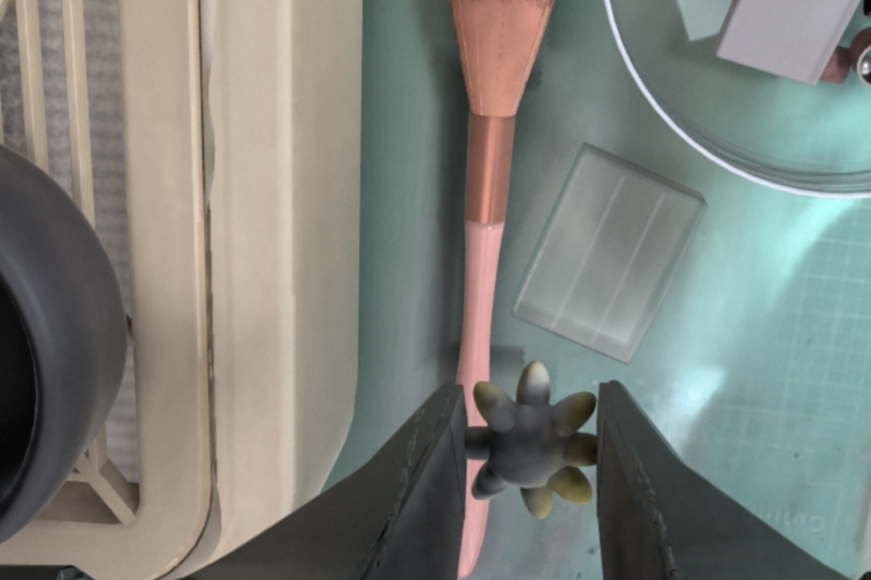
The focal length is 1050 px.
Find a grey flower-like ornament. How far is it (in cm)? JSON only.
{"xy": [529, 425], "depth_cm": 14.5}
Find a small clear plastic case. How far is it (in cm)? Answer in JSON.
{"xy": [593, 234], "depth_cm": 29.0}
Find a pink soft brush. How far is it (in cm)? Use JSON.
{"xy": [494, 55], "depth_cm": 27.3}
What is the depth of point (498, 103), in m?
0.280
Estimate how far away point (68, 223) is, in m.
0.211
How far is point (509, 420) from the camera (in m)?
0.145
